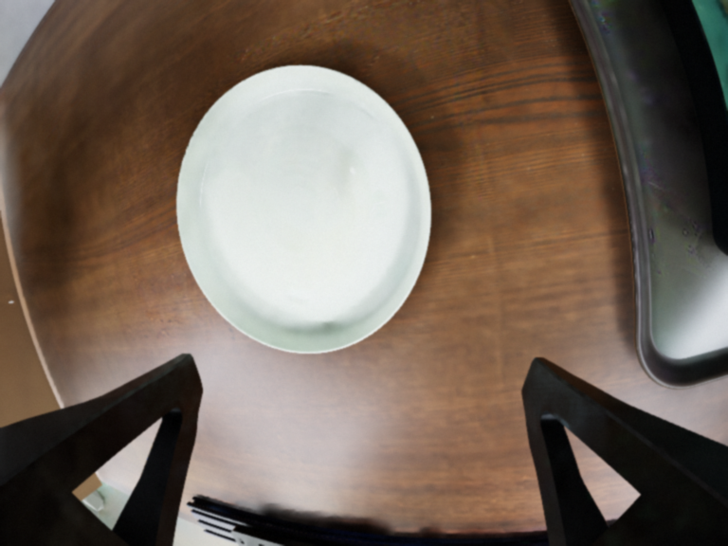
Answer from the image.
| point-to-point distance the white plate located at (302, 158)–pixel (339, 331) | 115 millimeters |
| pixel (194, 448) camera range | 355 millimeters |
| pixel (339, 331) camera distance | 241 millimeters |
